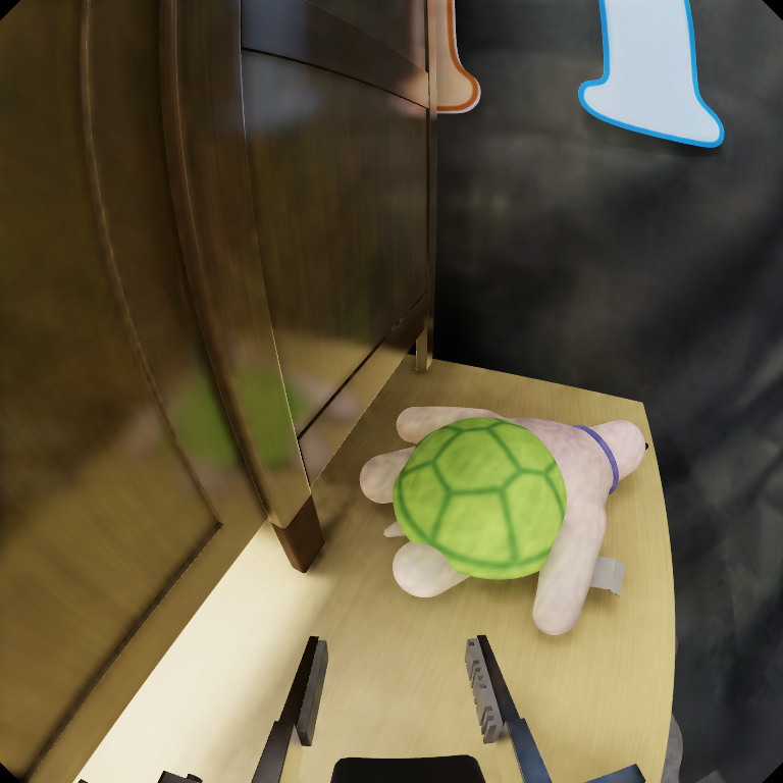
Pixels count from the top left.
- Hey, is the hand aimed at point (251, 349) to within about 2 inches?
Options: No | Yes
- No
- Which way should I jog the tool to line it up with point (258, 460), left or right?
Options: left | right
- left
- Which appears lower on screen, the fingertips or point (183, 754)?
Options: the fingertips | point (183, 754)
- point (183, 754)
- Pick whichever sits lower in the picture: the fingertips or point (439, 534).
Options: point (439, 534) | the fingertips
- the fingertips
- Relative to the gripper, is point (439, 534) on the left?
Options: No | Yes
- No
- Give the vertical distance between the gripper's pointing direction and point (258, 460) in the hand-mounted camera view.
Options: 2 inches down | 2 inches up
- 2 inches up
